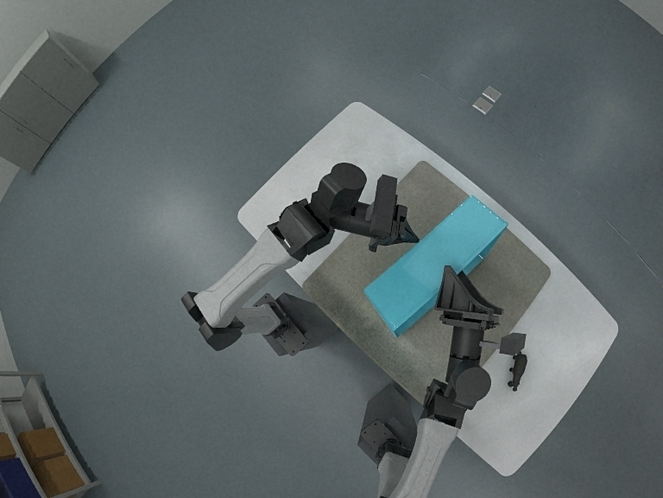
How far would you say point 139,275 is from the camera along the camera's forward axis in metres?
1.774

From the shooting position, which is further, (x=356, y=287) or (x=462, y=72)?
(x=462, y=72)

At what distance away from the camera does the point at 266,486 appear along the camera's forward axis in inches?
53.59

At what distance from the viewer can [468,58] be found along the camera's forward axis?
178.5 cm

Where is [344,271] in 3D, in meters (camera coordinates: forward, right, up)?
(0.843, 0.035, -0.057)

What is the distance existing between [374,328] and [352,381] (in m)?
0.776

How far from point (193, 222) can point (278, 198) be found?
1.083 m

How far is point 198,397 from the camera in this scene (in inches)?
60.42

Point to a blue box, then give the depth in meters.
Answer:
[457,245], 0.585 meters

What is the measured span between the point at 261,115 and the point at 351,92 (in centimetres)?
58.7

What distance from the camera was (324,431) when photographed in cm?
140.1

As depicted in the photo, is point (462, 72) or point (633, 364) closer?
point (633, 364)

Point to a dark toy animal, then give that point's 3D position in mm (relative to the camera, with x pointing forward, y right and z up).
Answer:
(521, 357), at (681, 476, -271)

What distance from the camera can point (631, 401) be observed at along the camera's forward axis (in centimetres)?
111.9

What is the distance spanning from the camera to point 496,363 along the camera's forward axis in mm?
723

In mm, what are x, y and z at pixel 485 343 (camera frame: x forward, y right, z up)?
(483, 258, -158)

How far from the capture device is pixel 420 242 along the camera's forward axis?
608 millimetres

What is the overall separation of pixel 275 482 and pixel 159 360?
3.096 feet

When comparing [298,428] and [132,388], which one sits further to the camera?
[132,388]
